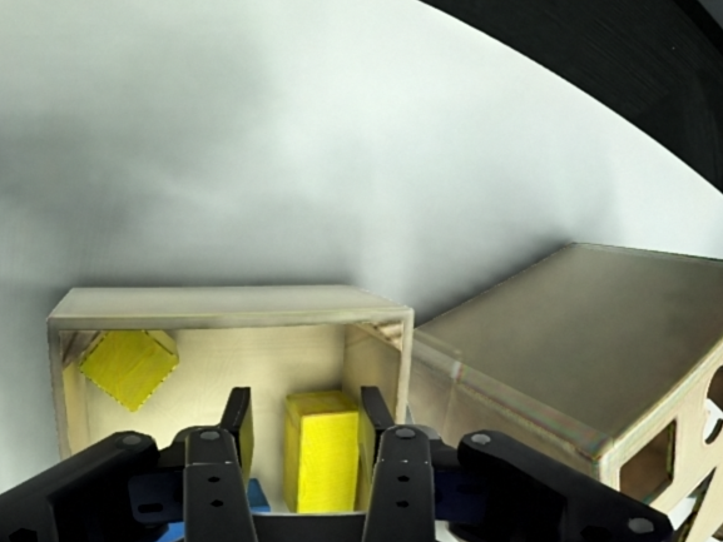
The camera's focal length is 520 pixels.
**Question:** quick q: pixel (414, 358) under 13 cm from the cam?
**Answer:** no

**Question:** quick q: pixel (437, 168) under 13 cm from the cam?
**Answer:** no

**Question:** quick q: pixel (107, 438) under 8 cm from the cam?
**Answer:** no

